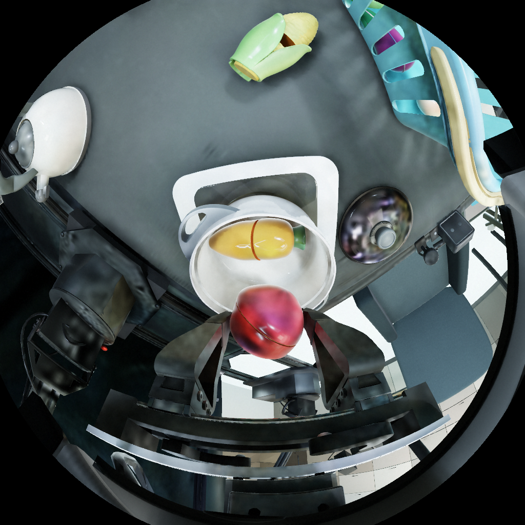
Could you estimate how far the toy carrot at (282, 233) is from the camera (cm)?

15.3 centimeters

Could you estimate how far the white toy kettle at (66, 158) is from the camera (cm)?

12.1 centimeters

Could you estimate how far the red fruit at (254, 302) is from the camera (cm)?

12.0 centimeters

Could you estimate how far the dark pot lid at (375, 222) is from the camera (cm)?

20.5 centimeters

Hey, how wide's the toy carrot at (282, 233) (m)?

0.043 meters

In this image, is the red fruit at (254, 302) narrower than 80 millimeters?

yes

